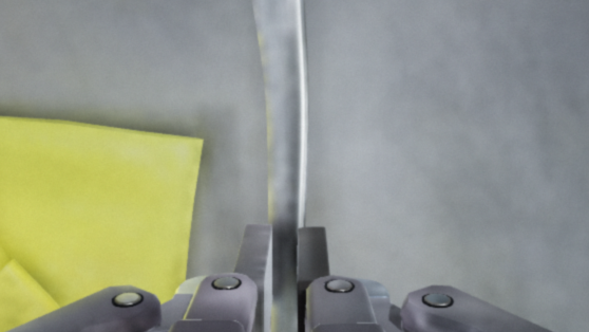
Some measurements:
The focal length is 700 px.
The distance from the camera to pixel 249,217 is 23 centimeters.
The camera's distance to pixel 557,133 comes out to 21 centimeters.
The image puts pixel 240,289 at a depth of 13 centimeters.
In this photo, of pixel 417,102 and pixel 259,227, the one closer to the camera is pixel 259,227.
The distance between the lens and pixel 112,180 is 22 centimeters.
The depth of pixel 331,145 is 22 centimeters.
